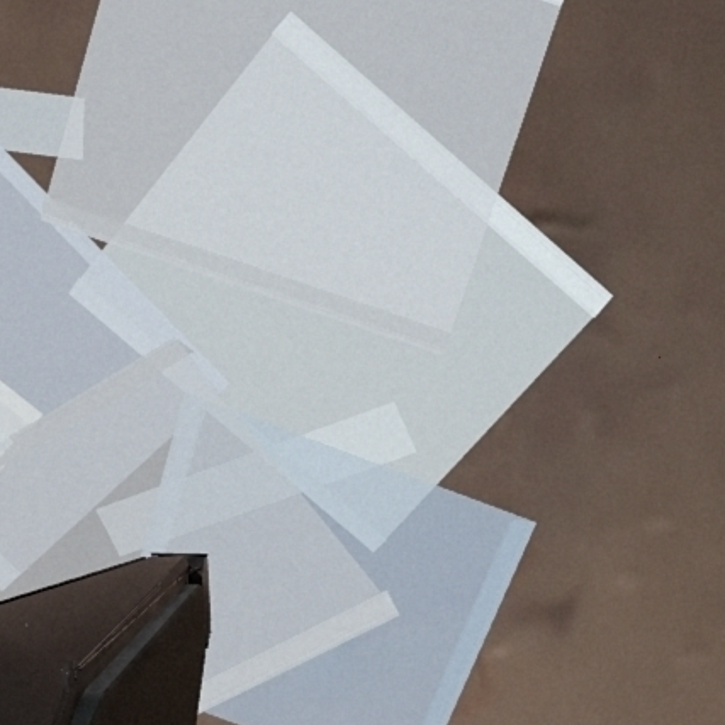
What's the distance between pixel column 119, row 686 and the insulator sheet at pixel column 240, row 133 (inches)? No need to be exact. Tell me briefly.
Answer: 3 in
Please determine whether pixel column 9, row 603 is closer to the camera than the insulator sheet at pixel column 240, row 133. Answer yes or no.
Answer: yes
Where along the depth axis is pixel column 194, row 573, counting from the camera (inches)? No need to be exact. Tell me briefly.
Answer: Its depth is about 4 in.
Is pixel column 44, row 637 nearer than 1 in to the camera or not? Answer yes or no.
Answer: no
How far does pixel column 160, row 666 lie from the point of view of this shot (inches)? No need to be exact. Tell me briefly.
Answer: The camera is 4 in from pixel column 160, row 666.
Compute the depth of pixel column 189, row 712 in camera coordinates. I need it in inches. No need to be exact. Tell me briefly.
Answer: That's 4 in.
